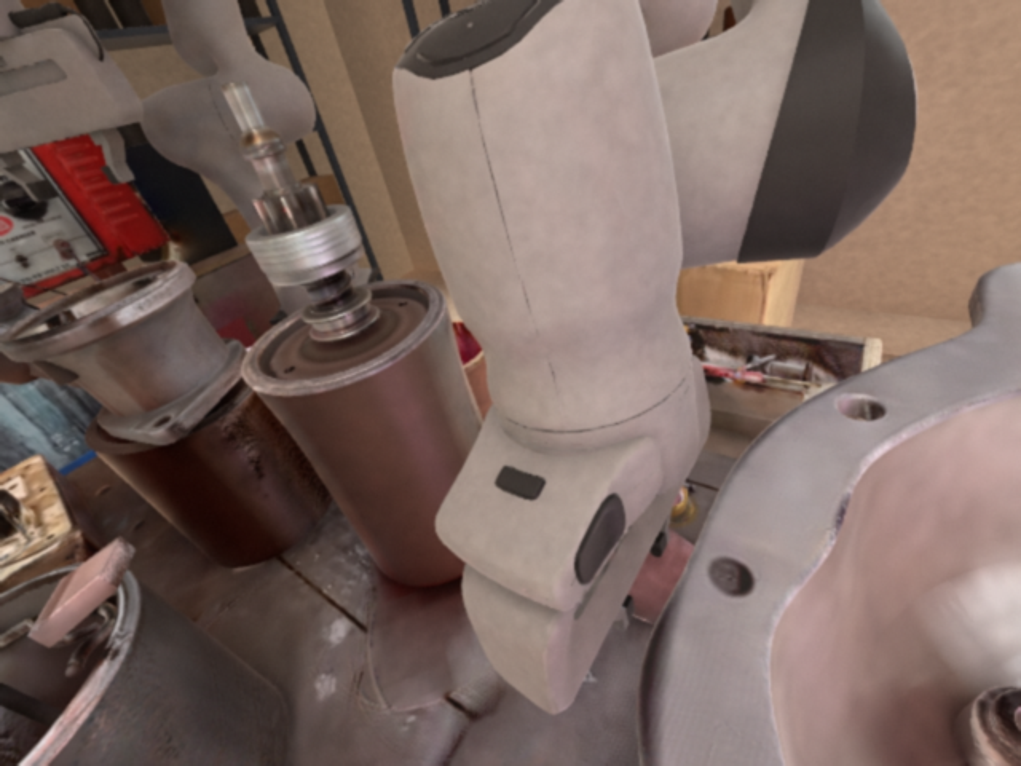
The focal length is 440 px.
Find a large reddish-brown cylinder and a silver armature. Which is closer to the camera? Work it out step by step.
Large reddish-brown cylinder: pixel (396, 461), depth ≈ 27.3 cm
Silver armature: pixel (310, 232), depth ≈ 22.9 cm
Depths: 22.9 < 27.3
Closer to the camera: silver armature
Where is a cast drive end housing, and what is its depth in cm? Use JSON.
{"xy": [123, 361], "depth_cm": 29.3}
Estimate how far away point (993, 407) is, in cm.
16.1
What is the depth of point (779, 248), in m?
0.191
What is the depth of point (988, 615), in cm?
17.7
